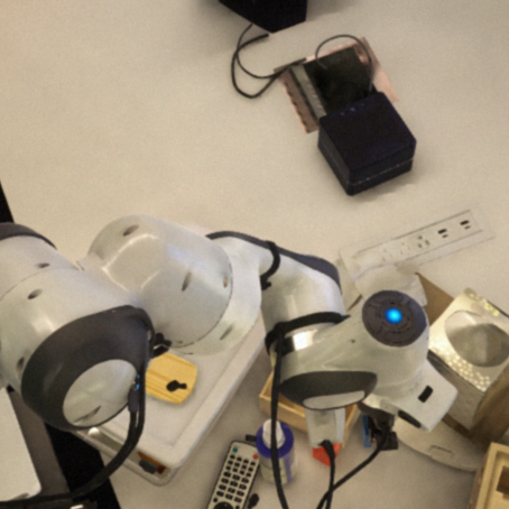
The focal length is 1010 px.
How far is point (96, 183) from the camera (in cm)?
168.6
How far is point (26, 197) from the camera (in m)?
1.690
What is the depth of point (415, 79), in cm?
170.0
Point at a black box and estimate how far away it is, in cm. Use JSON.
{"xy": [345, 142], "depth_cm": 158.1}
